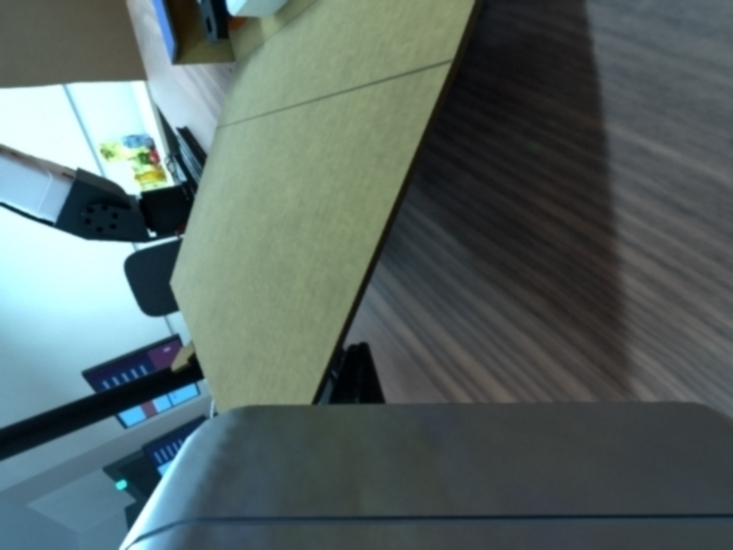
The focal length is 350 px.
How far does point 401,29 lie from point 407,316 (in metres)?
0.13

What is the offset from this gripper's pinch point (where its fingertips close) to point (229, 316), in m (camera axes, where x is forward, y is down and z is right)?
(0.035, -0.010, -0.060)

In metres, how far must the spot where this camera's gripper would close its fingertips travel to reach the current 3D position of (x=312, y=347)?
0.03

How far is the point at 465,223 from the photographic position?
137mm

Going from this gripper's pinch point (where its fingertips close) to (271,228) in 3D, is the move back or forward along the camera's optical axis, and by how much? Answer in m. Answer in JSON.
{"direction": "forward", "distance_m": 0.020}

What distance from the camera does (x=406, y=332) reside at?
0.20 meters

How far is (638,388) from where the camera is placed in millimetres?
101

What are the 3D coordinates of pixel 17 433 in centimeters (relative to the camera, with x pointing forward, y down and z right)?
(27.3, 12.4, -27.2)

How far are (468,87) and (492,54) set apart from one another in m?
0.01

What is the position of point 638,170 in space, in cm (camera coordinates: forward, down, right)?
(8.5, -2.5, 6.6)

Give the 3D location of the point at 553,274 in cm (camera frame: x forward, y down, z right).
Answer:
(11.2, 0.0, 6.0)

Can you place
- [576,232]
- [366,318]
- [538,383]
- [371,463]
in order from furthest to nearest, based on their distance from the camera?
[366,318] → [538,383] → [576,232] → [371,463]

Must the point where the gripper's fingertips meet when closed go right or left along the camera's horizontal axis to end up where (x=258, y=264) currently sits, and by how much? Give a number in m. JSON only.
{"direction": "left", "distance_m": 0.043}

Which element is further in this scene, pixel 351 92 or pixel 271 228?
pixel 271 228

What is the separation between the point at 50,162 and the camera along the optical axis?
39.7cm

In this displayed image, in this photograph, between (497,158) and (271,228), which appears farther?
(271,228)

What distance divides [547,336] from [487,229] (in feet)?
0.14

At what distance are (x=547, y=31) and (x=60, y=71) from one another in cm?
97.6

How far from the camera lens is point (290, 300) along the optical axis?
0.386ft

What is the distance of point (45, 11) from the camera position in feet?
2.13

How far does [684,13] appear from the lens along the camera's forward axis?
2.77 inches

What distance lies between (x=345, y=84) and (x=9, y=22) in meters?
0.91

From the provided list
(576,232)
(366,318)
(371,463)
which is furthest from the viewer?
(366,318)

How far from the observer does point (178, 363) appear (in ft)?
0.63

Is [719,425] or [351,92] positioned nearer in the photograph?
[719,425]

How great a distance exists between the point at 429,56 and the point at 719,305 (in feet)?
0.30

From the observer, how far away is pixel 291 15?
0.621ft
